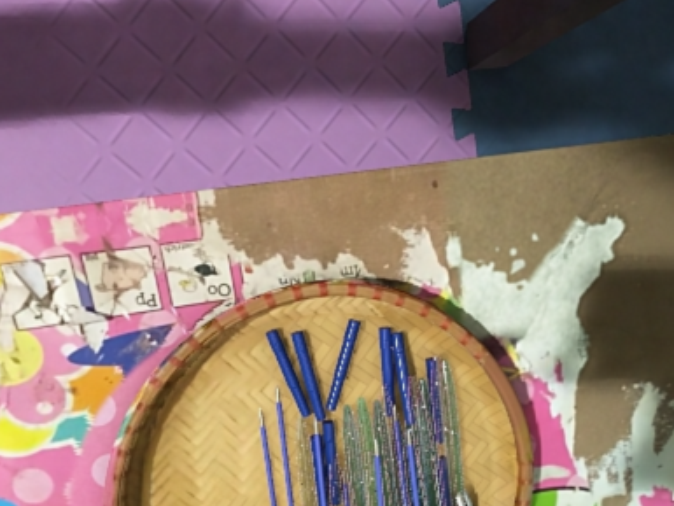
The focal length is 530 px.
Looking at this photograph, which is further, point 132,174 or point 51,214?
point 132,174

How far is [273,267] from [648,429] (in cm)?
29.0

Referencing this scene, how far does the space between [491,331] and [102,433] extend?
24.5cm

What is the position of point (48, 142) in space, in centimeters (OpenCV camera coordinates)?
(-28.6, -10.2, 54.6)

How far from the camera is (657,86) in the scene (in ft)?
2.202

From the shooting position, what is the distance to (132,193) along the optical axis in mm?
562

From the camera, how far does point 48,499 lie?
0.937ft

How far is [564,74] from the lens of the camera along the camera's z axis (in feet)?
2.125

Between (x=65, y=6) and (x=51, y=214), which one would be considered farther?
(x=65, y=6)

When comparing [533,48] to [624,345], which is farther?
[533,48]

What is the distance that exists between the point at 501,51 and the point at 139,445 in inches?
19.16

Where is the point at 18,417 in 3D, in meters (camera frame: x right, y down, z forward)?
(-0.180, 0.094, 0.281)

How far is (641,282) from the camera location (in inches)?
13.88

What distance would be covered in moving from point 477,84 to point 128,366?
0.497 metres

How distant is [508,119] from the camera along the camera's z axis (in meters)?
0.638

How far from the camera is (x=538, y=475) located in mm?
347

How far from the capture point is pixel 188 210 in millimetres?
296
